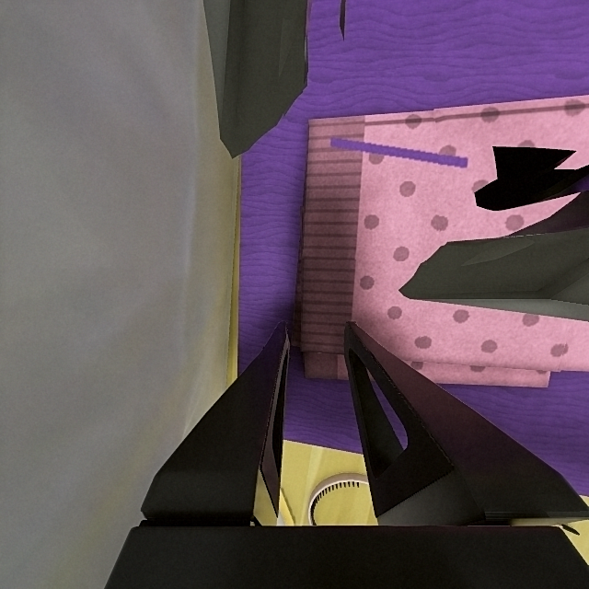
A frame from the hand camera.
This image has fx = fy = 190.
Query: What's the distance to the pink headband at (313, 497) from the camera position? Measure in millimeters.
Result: 269 mm
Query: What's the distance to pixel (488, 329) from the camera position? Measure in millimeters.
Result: 114 mm
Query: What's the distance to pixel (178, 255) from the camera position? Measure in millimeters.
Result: 108 mm
